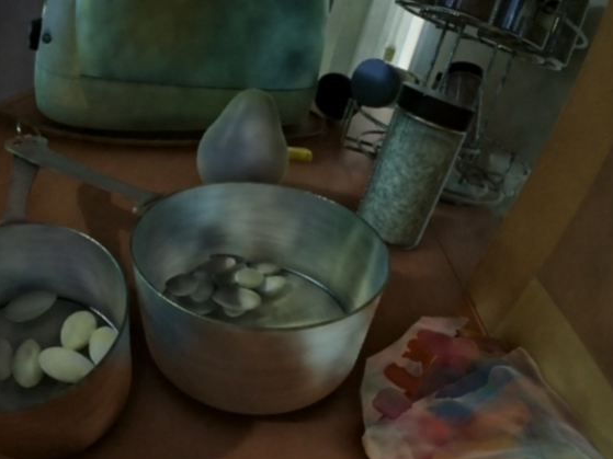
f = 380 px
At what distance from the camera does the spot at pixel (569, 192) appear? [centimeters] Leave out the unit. 13.6
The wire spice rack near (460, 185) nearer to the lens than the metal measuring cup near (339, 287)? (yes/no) No.
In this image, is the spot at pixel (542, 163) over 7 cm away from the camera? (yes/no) Yes.
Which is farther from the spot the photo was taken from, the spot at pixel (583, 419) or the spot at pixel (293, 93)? spot at pixel (293, 93)
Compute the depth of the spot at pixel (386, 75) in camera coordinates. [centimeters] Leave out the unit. 30.0
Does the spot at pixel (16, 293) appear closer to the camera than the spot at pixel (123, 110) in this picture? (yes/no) Yes.
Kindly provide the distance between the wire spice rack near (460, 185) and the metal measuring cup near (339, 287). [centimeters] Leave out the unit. 23.2
